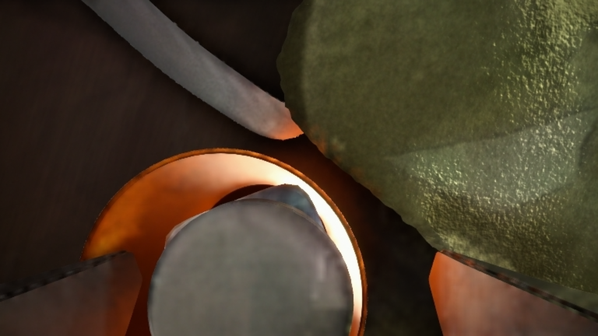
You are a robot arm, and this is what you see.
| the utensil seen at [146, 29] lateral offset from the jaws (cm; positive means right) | -6.5 |
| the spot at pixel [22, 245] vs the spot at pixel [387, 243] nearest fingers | spot at pixel [387, 243] |
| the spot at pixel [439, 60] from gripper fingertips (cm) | 7.6 |
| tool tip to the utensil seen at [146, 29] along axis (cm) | 12.4 |
